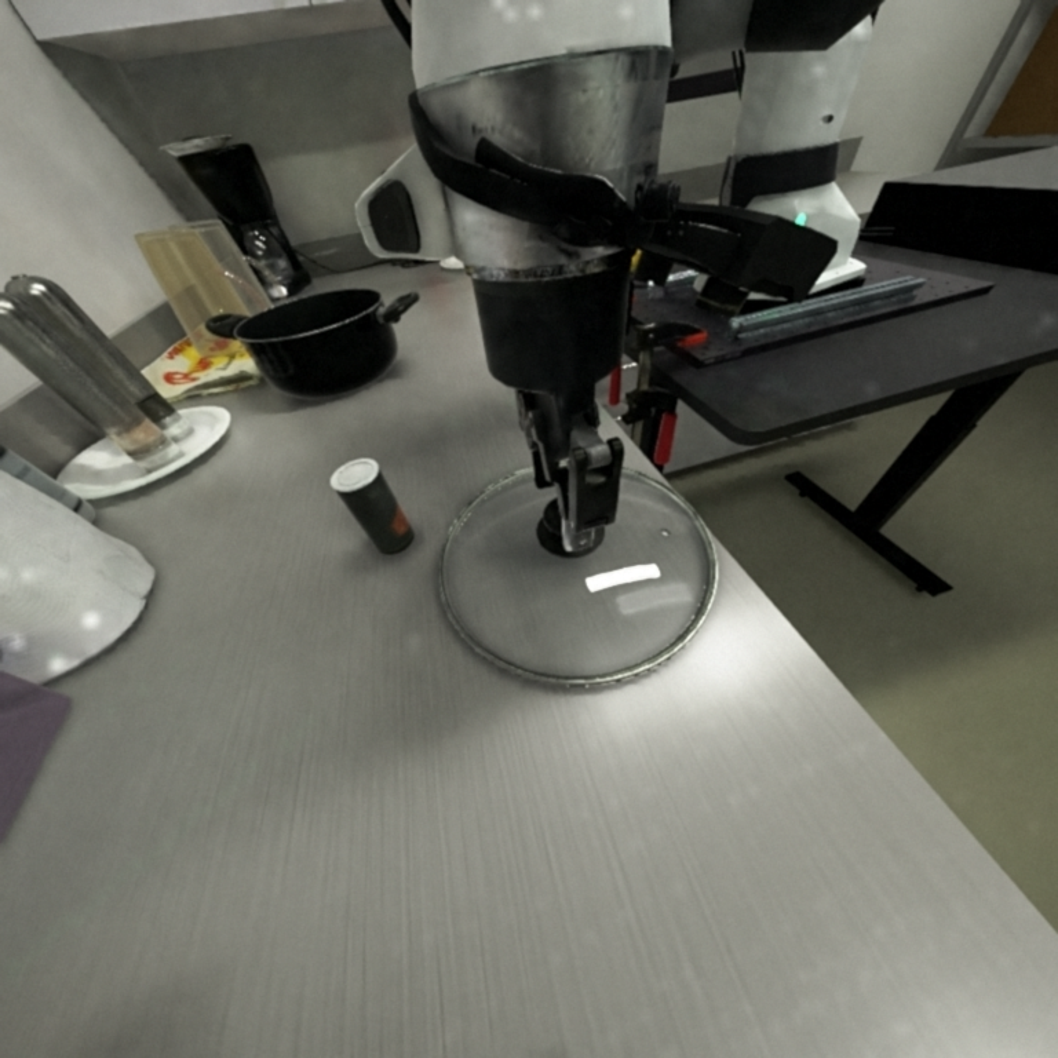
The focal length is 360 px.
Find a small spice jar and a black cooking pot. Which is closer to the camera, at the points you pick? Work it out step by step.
Small spice jar: pixel (389, 535), depth ≈ 33.1 cm
Black cooking pot: pixel (357, 328), depth ≈ 55.3 cm
Depths: 33.1 < 55.3
Closer: small spice jar
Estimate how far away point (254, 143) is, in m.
1.053
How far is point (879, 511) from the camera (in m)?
1.218
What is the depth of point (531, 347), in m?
0.158
